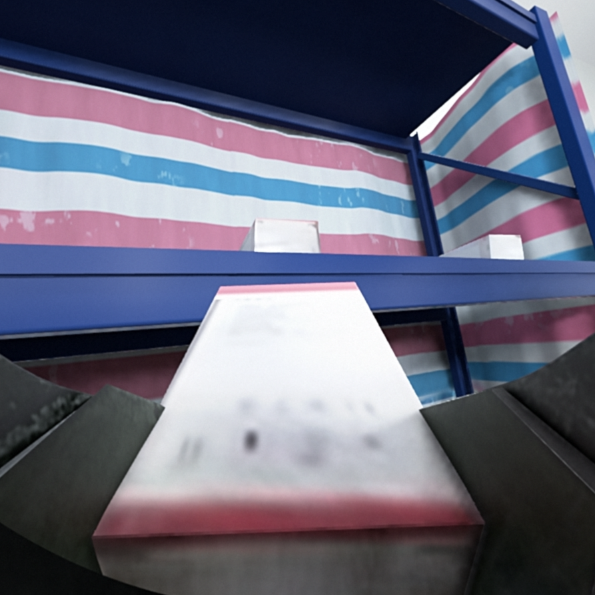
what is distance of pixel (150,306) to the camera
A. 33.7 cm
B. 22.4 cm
B.
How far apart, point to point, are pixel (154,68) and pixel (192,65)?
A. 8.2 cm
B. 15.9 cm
A.
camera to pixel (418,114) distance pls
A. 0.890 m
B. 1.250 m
A.
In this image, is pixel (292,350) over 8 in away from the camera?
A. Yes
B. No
B.
